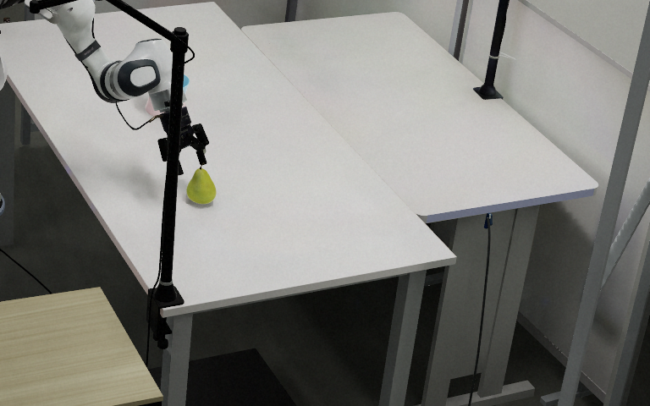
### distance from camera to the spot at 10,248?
around 5.32 meters

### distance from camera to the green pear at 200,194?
around 4.18 meters

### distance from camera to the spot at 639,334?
around 4.64 meters

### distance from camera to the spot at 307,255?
around 4.06 meters

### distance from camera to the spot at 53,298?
around 3.89 meters

